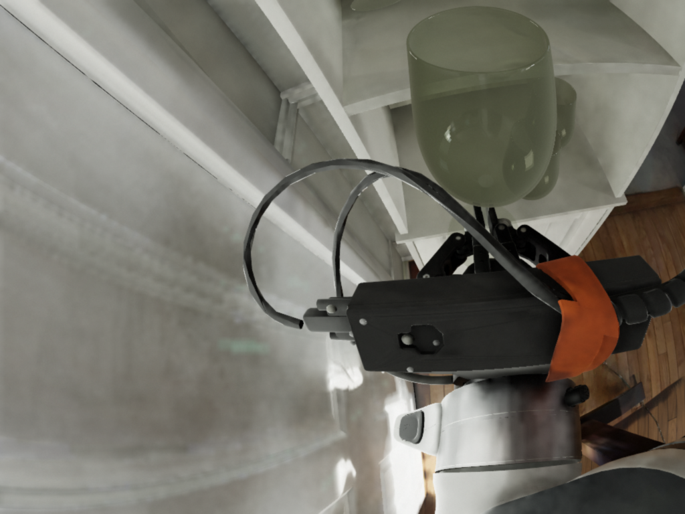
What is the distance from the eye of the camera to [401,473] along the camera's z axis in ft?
2.339

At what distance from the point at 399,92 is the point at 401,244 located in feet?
3.284

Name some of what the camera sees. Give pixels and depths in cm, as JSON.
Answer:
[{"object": "wine glass", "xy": [509, 66], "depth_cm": 14.5}]

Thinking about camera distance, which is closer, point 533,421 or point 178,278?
point 533,421

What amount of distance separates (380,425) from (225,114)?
2.318 feet

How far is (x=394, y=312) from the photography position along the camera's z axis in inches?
4.38

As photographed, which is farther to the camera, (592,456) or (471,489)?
(592,456)

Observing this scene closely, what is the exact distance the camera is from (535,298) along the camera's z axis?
90 millimetres

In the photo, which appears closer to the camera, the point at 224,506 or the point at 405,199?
the point at 224,506

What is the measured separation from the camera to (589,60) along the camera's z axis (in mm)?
151

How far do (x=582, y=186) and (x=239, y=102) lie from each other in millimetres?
545

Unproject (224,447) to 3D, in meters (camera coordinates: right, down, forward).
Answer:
(-0.118, 0.190, 0.243)

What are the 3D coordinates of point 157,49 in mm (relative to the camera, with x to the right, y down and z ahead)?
(-198, -222, 226)

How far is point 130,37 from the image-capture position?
189 mm

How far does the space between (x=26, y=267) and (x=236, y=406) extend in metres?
0.238

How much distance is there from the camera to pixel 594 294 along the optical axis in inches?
3.04

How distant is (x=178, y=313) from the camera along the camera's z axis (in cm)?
24.6

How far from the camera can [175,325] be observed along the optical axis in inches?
9.41
